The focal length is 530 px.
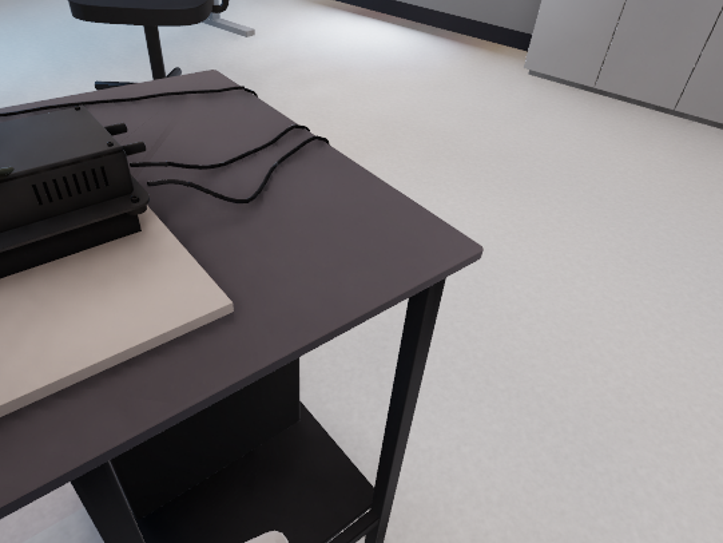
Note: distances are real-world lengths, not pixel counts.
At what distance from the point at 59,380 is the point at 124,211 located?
149 millimetres

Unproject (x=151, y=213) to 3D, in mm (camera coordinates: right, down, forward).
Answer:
(-191, -53, 477)

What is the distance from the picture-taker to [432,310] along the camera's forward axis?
550 millimetres

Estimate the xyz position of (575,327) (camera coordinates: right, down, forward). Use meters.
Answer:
(0.588, 0.153, 1.448)

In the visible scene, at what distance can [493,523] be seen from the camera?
1013 mm

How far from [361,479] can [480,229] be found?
1102 millimetres

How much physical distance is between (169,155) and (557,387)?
1.067m

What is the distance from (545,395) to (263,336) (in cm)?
104.3

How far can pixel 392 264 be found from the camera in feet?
1.517

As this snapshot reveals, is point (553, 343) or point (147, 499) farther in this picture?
point (553, 343)

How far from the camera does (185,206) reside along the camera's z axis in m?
0.506

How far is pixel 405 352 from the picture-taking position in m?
0.596

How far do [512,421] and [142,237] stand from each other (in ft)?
3.240

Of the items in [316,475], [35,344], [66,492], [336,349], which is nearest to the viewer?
[35,344]

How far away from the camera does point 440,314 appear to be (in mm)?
1444

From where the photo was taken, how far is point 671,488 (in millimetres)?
1097

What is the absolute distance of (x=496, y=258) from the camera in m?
1.658

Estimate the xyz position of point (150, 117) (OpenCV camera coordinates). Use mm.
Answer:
(-260, -190, 648)

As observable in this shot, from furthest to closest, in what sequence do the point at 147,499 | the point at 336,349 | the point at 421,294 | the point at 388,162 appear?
the point at 388,162 > the point at 336,349 > the point at 147,499 > the point at 421,294

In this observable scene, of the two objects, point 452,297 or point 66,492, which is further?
point 452,297

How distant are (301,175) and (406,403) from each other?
0.985 ft

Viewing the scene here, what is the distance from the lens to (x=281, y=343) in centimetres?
38.3

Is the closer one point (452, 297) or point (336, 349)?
point (336, 349)
